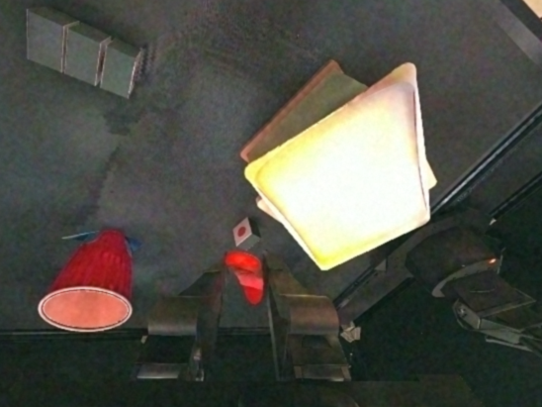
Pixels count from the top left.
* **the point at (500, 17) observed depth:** 31 centimetres
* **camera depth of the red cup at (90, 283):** 26 centimetres
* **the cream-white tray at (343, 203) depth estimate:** 27 centimetres
